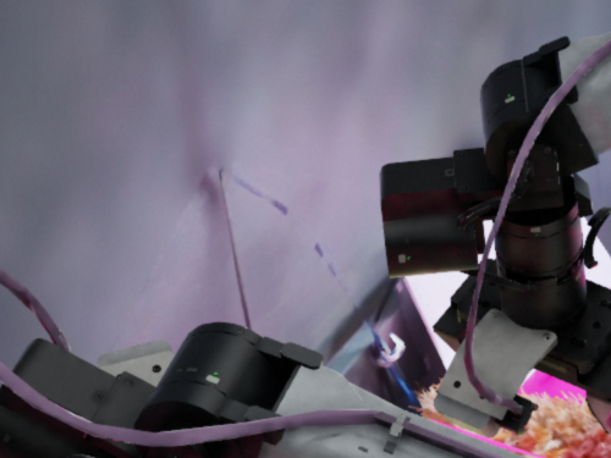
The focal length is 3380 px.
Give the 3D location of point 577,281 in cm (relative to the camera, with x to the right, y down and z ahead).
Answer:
(17.7, 3.4, 219.4)

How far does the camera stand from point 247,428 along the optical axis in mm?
1622

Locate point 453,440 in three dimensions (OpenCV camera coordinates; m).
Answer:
(0.072, 0.103, 1.642)

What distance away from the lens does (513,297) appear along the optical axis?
7.212 ft

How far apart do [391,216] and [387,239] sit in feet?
0.05

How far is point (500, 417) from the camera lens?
2.19 m

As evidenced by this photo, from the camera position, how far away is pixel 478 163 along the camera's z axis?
2160 millimetres

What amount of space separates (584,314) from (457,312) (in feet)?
0.28

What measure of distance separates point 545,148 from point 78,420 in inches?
22.85

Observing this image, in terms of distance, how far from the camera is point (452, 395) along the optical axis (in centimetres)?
220.6

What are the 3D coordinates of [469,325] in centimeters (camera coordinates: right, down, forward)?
(10.0, 5.9, 204.6)

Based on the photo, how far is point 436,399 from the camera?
2.21 meters

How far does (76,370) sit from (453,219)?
1.634ft

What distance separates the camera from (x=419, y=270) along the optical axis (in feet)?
7.11

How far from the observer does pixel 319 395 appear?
165.8 centimetres

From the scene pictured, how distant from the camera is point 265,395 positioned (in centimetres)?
166.9

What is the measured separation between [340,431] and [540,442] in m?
0.92
